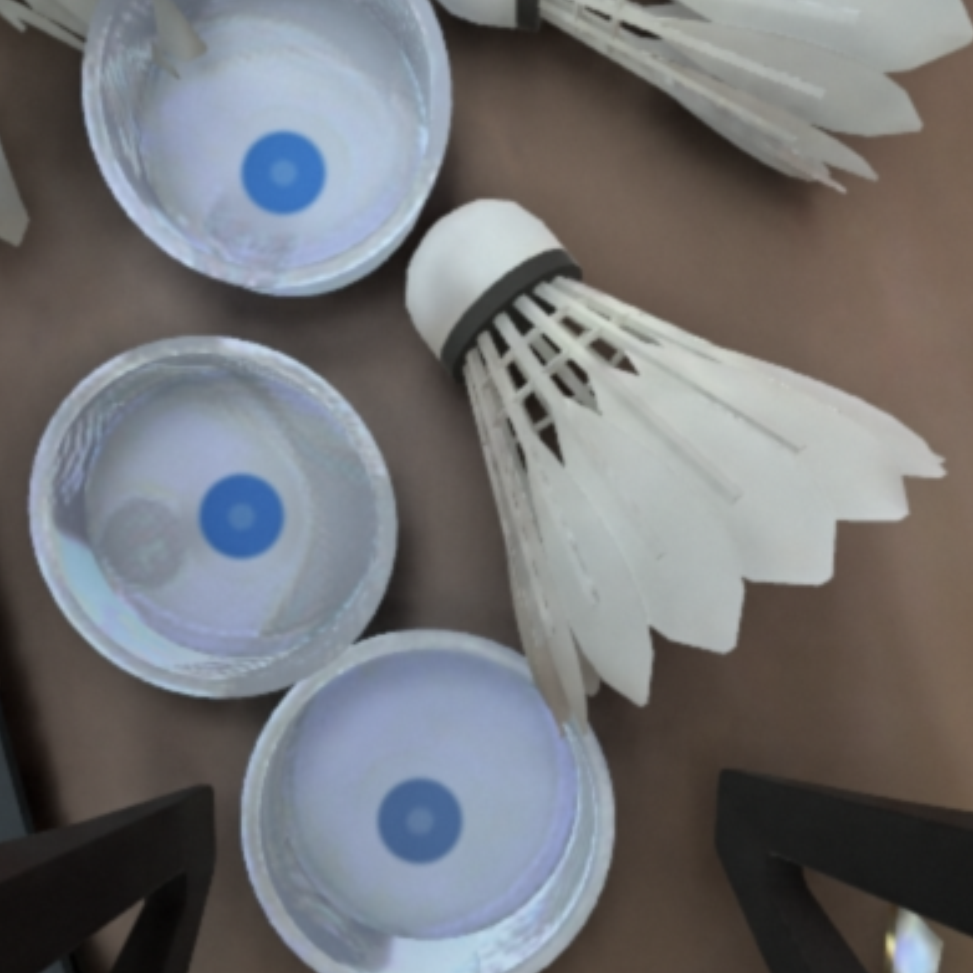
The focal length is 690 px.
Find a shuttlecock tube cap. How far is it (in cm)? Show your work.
Location: (250, 153)
Opposite edges: (84, 107), (450, 107)
Span in pixels = 450 - 84 = 366 px
True span ≈ 6.3 cm
Depth = focal length · true span / span in pixels = 690 · 6.3 / 366 = 11.9 cm
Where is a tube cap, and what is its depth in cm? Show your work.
Location: (461, 857)
Opposite edges: (298, 684), (554, 960)
Span in pixels = √((554 - 298)² + (960 - 684)²) = 376 px
True span ≈ 6.5 cm
Depth = focal length · true span / span in pixels = 690 · 6.5 / 376 = 11.9 cm
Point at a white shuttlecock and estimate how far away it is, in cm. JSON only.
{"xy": [705, 441], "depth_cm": 8.9}
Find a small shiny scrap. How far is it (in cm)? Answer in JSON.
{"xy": [907, 941], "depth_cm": 12.9}
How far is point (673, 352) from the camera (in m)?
0.099
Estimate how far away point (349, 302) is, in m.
0.133
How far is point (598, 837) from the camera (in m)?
0.120
